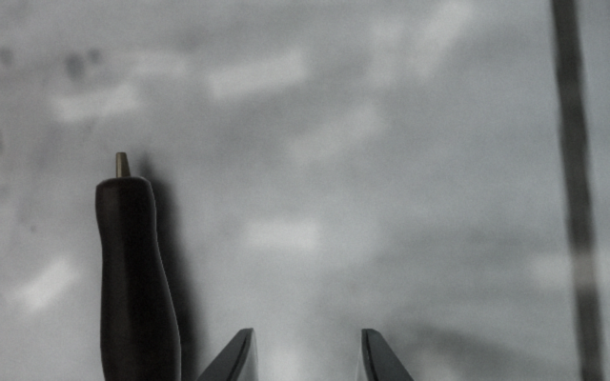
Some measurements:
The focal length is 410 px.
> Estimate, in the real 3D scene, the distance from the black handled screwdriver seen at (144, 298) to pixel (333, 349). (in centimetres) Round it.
6 centimetres
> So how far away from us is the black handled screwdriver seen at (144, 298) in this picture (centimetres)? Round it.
12 centimetres
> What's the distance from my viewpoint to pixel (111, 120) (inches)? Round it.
6 inches
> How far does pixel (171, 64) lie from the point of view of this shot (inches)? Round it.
5 inches
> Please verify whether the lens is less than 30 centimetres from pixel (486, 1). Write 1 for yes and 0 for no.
1
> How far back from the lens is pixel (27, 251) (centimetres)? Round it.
16 centimetres
